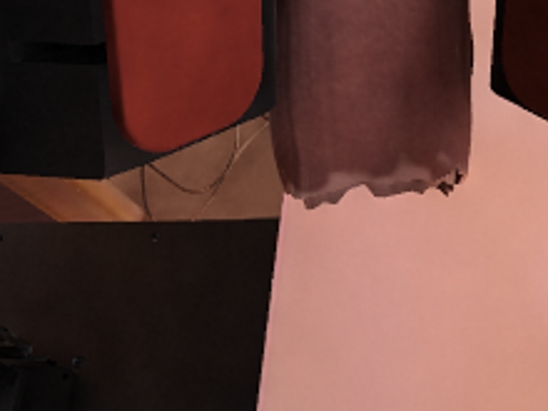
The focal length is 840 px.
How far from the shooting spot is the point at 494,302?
1.062ft

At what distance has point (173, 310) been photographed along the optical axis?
94.1cm

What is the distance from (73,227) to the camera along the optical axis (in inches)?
40.24

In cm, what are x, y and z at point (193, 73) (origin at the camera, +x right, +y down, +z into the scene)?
(-1.2, -2.0, 12.7)

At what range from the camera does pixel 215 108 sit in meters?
0.133

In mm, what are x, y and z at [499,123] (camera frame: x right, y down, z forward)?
(97, -35, 356)

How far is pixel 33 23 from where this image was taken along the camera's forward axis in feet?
0.376

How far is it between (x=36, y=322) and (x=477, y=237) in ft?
2.417

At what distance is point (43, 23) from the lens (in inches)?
4.51

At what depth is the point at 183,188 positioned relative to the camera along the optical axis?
1.492 m

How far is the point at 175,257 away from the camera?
968mm

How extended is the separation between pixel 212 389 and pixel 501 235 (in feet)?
1.971

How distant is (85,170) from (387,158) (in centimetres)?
5.6

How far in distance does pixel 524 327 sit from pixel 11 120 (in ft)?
0.792

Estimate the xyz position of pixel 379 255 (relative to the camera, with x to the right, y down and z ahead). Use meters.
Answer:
(0.043, 0.020, 0.344)

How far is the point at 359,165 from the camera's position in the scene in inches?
6.01
